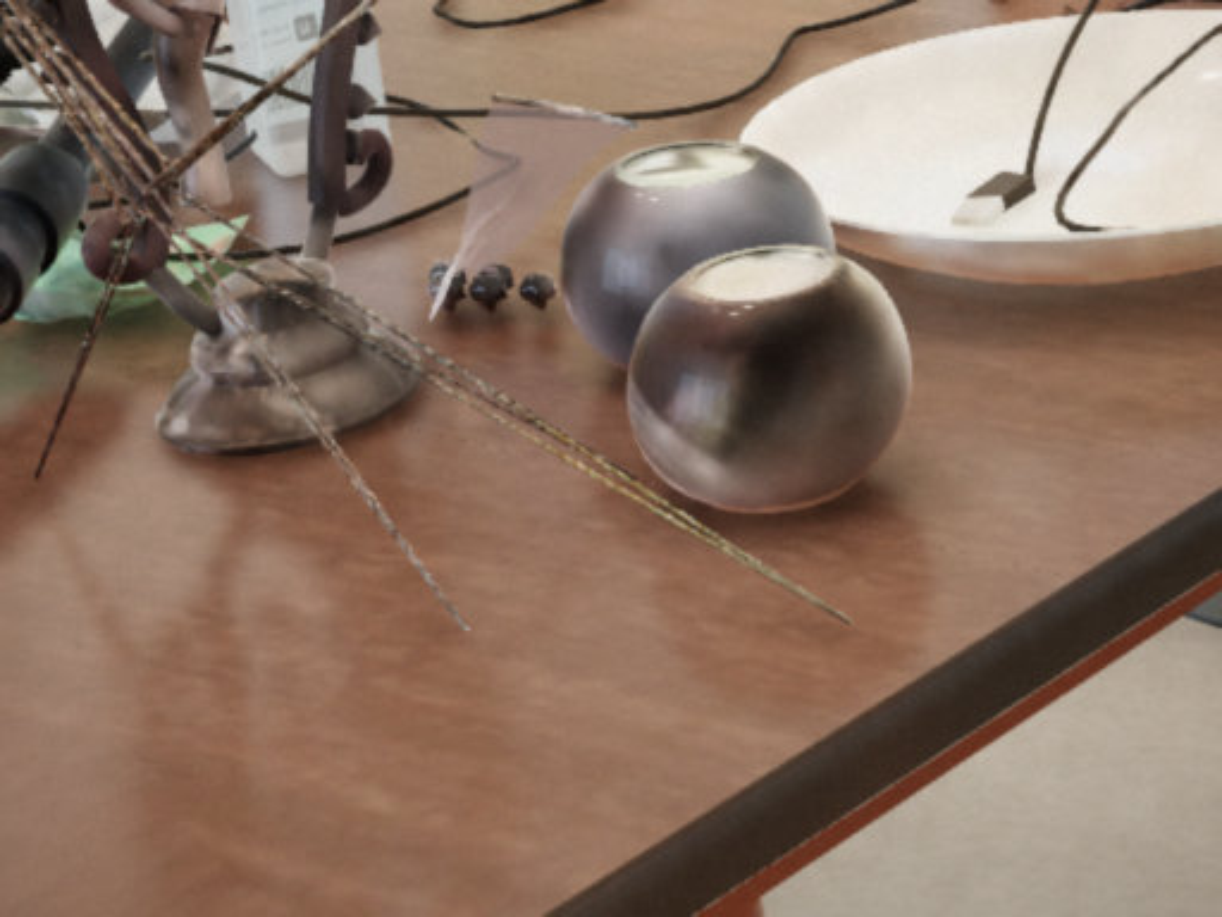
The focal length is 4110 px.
Prompt: Before I do anything, I need to know how wide the round candle holder at pixel (803, 357) is. Use centimeters.
Response: 7.4 cm

Prompt: The black cable at pixel (989, 206) — depth? Use centimeters.
Response: 125.4 cm

Prompt: distance camera the wire ornament
Use centimeters.
Response: 104.3 cm

